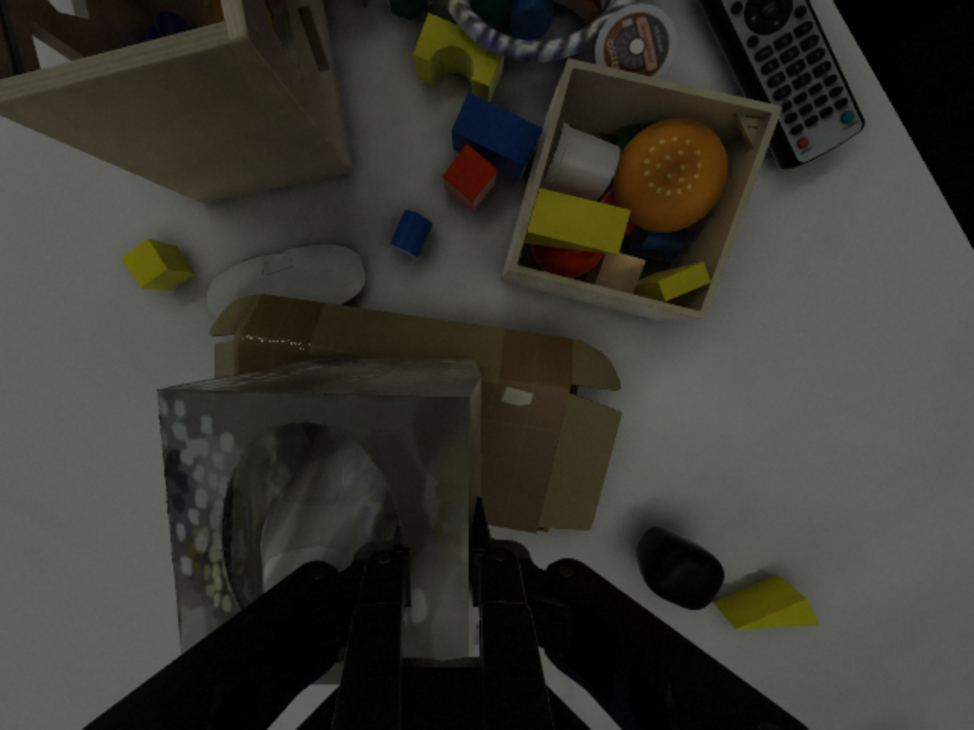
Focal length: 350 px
How much space is there between your fingertips and the toy burger bun? I need it in cm.
=> 26.1
How far forward until the jaws are level with the yellow block @ x=758, y=599? I need it in cm.
=> 12.5
the move, not forward, that aims the claw at the yellow block @ x=758, y=599? I need it in cm.
=> right: 26.9 / down: 15.0
